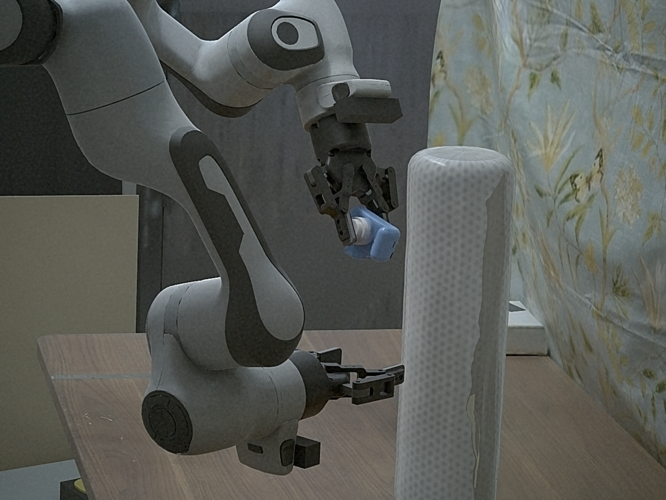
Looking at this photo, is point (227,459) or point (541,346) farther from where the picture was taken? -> Point (541,346).
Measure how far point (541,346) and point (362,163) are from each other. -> 55 cm.
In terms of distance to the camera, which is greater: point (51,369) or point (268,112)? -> Point (268,112).
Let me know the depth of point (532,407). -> 361 cm.
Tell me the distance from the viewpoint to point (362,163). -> 344 cm.
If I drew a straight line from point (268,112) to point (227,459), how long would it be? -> 183 cm.
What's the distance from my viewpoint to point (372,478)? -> 329 cm.
